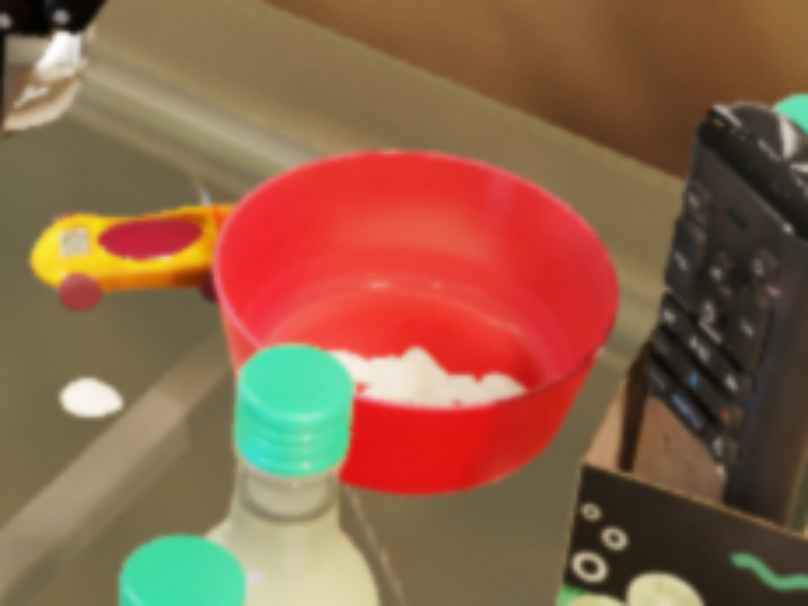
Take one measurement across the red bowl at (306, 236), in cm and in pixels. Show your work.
Physical size ≈ 12.0 cm
Edge pixels: (282, 172), (550, 440)
Size in the image = sqrt((550 - 282)^2 + (440 - 172)^2) = 379 px
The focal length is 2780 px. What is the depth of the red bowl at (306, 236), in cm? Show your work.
Depth = focal length * physical size / size in the image = 2780 * 12.0 / 379 = 88.0 cm
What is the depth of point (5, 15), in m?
0.845
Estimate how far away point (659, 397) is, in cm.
68.5
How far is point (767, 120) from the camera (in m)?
0.648
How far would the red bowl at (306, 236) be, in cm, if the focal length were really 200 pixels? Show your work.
Depth = focal length * physical size / size in the image = 200 * 12.0 / 379 = 6.3 cm
